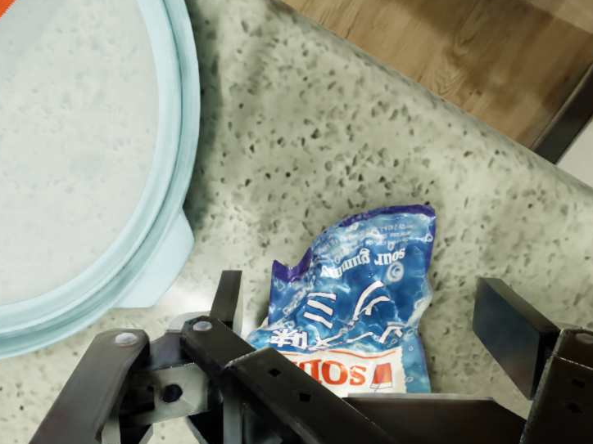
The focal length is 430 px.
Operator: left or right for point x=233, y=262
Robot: left
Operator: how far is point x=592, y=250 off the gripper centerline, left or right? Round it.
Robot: right: 10 cm
